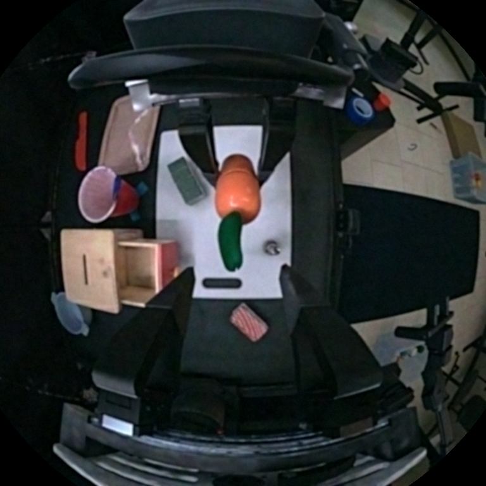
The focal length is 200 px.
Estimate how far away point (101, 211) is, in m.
0.327
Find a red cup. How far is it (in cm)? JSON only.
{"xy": [96, 183], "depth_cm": 30.6}
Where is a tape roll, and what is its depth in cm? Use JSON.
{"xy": [363, 104], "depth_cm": 53.4}
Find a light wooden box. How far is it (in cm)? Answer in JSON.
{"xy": [94, 274], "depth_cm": 29.3}
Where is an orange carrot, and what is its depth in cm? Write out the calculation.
Pixel: (234, 186)
Edge pixels: (217, 212), (259, 212)
Size in the image = 259 - 217 = 42 px
True size ~ 3.4 cm
Depth = focal length * true size / size in the image = 200 * 3.4 / 42 = 16.2 cm
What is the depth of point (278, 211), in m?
0.389
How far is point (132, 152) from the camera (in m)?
0.386
